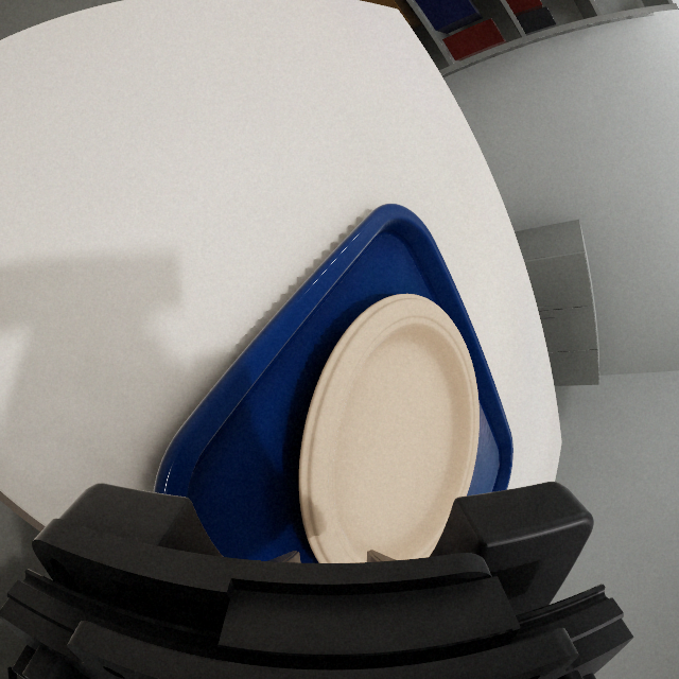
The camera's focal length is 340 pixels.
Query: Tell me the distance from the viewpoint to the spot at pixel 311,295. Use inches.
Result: 7.0 in
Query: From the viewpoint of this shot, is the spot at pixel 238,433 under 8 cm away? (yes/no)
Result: no
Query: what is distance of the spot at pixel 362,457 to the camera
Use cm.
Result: 21.3 cm
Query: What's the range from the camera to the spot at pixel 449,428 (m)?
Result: 0.302 m
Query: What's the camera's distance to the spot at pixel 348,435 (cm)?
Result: 20.5 cm
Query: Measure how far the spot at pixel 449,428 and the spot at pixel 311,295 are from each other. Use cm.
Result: 20.2 cm
